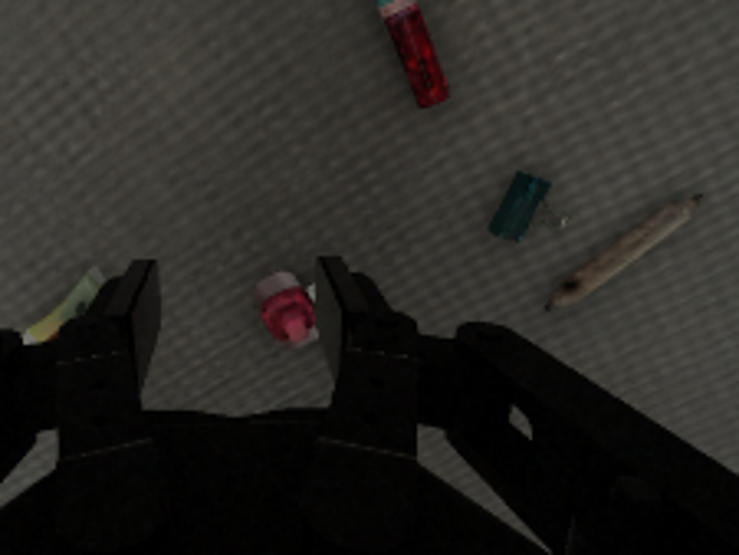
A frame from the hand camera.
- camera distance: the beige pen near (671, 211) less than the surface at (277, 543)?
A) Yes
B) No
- B
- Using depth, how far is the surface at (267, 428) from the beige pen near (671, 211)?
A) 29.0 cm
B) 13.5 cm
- A
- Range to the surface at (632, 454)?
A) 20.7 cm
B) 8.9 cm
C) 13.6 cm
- B
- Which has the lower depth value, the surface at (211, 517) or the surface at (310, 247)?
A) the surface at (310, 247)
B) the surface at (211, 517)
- B
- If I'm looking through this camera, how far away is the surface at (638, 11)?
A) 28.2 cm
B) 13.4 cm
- A
